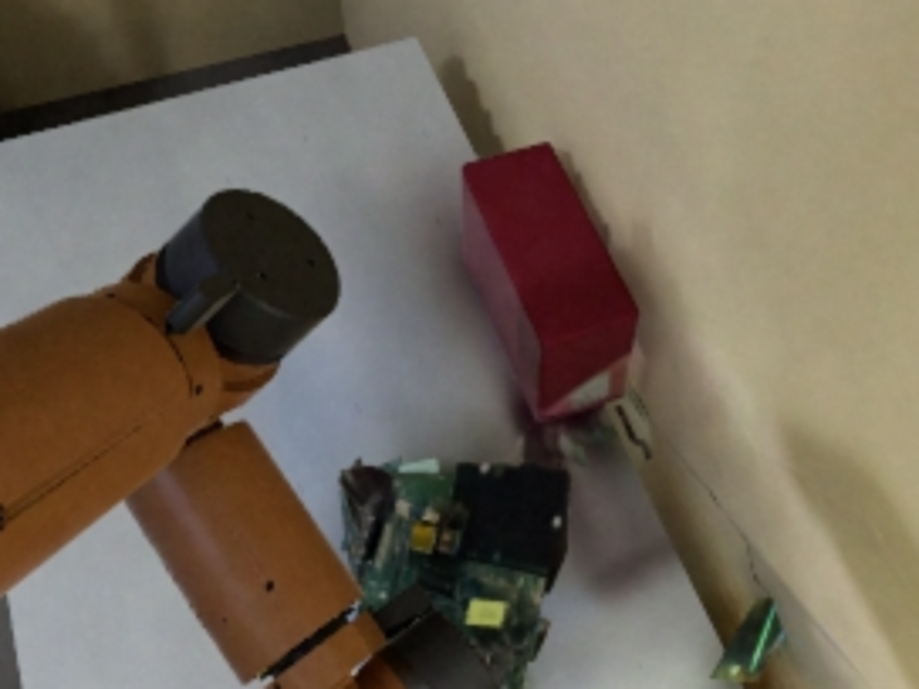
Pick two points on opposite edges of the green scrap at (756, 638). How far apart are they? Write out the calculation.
Physical size ≈ 6.9 cm
Endpoints: (735, 678), (774, 608)
Size in pixels = √((774 − 735)² + (678 − 608)²) = 80 px
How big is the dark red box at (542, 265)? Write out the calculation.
Physical size ≈ 26.9 cm
Endpoints: (492, 155), (604, 402)
Size in pixels = √((604 − 492)² + (402 − 155)²) = 271 px
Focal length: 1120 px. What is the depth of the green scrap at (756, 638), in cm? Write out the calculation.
Distance from the camera = focal length × physical size / size in pixels = 1120 × 6.9 / 80 = 96.6 cm
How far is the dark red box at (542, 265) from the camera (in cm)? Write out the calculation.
Distance from the camera = focal length × physical size / size in pixels = 1120 × 26.9 / 271 = 111.2 cm
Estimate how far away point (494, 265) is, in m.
1.086
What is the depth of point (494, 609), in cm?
89.3
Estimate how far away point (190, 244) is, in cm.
63.0
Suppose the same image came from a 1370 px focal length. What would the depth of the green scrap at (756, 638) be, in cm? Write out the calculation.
Distance from the camera = focal length × physical size / size in pixels = 1370 × 6.9 / 80 = 118.2 cm
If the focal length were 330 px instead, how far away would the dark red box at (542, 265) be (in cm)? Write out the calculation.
Distance from the camera = focal length × physical size / size in pixels = 330 × 26.9 / 271 = 32.8 cm
